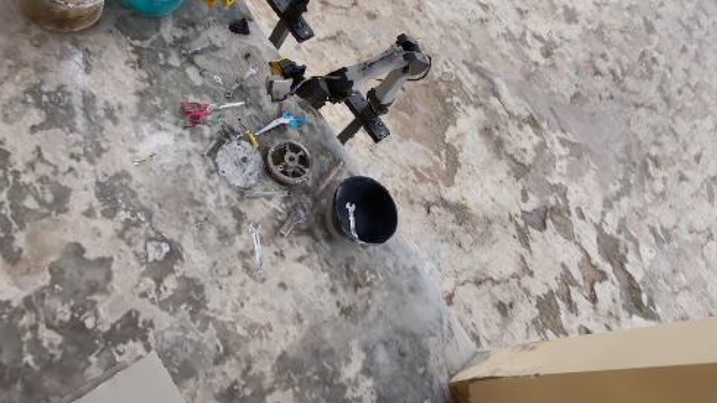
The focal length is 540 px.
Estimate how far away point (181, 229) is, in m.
1.486
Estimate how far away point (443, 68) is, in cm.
324.0
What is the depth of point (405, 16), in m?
3.239
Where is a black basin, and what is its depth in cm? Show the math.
Position in the image: (362, 191)
Opposite edges: (359, 243), (372, 178)
Apparent span = sqrt((372 - 359)^2 + (243 - 178)^2) = 66 px
Physical span ≈ 21.2 cm
Depth = focal length * physical span / apparent span = 540 * 21.2 / 66 = 173.5 cm
